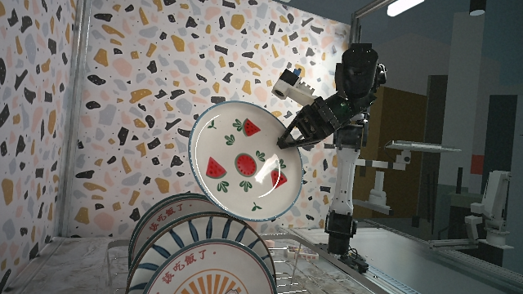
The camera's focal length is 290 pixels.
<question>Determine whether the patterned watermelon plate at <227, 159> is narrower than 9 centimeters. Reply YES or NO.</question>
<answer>NO.</answer>
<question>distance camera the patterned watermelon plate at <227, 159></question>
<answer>About 45.2 centimeters from the camera.</answer>
